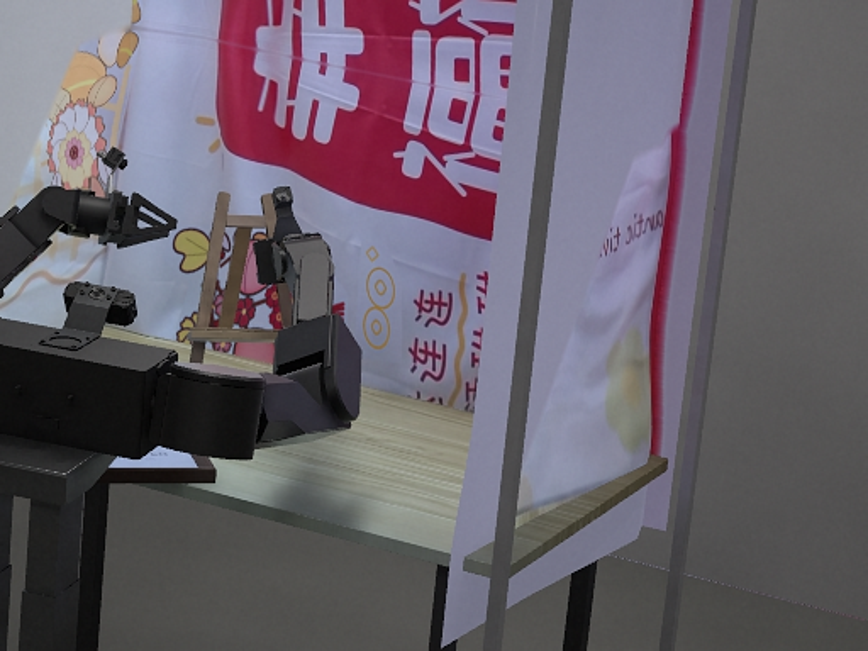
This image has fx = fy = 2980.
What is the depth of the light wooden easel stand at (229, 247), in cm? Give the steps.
Actual size ~ 23.2 cm
Opposite edges: (227, 193), (234, 342)
Size in pixels = sqrt((234 - 227)**2 + (342 - 193)**2) = 149 px
Distance = focal length * actual size / size in pixels = 2980 * 23.2 / 149 = 464.0 cm
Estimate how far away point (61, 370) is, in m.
3.701
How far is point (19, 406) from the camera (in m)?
3.731
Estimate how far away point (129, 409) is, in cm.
368.6
